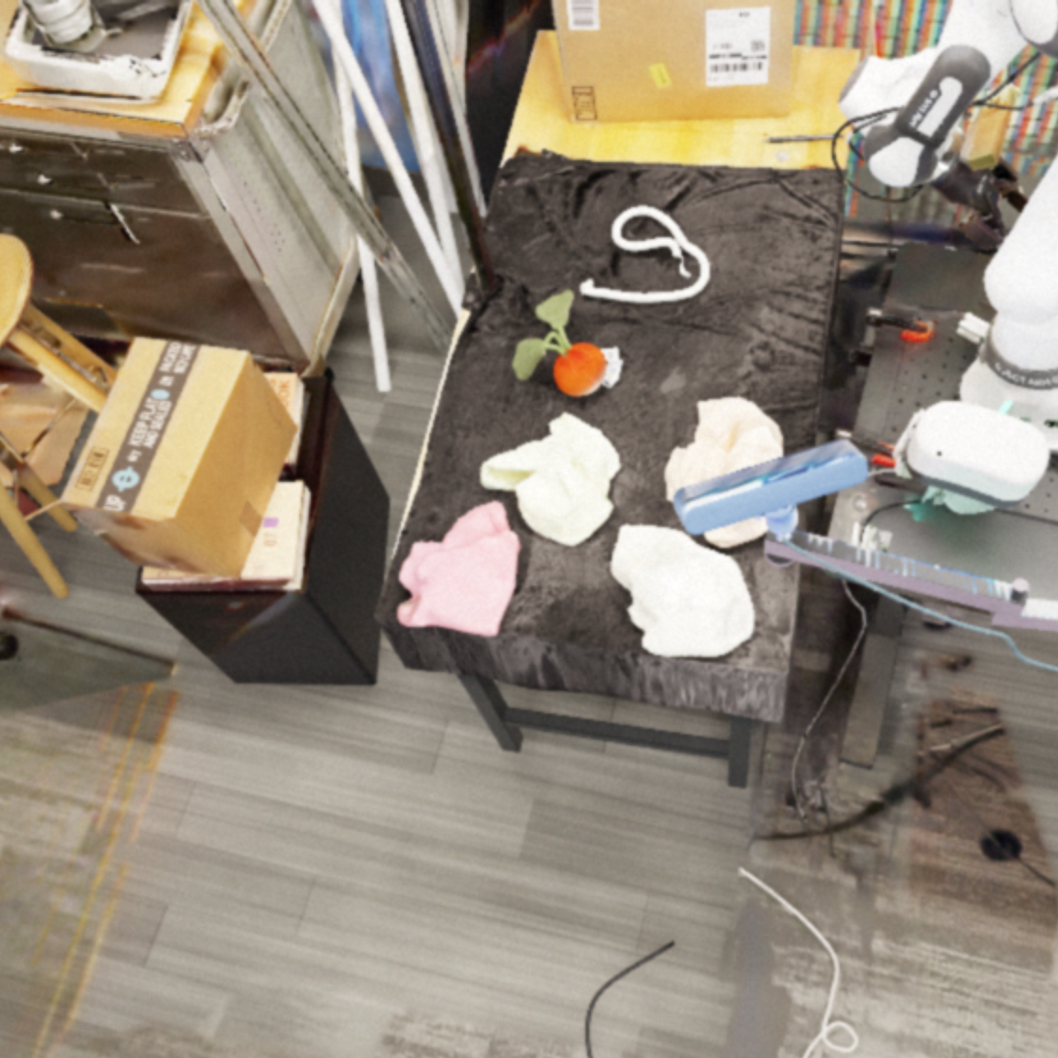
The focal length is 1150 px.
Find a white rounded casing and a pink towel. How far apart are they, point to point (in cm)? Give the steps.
White rounded casing: pixel (985, 467), depth ≈ 142.8 cm
Pink towel: pixel (460, 590), depth ≈ 162.5 cm
Offset in the image plane ≈ 69.6 cm
Depth offset = 162.5 − 142.8 = 19.7 cm
Straight-line distance = √(offset in the image plane² + depth offset²) = √(69.6² + 19.7²) = 72.3 cm
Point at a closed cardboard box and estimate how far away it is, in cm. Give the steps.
Location: (162, 464)
Edge pixels: (139, 566), (224, 348)
Span in the image = √((224 − 139)² + (566 − 348)²) = 234 px
True span ≈ 42.4 cm
Depth = focal length × true span ÷ span in the image = 1150 × 42.4 ÷ 234 = 208.4 cm
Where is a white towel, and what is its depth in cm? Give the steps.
Location: (691, 618)
Edge pixels: (682, 533), (682, 654)
Span in the image = 654 − 533 = 121 px
True span ≈ 17.7 cm
Depth = focal length × true span ÷ span in the image = 1150 × 17.7 ÷ 121 = 168.2 cm
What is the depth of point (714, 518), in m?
1.031
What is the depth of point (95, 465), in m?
1.905
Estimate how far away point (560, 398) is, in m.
1.804
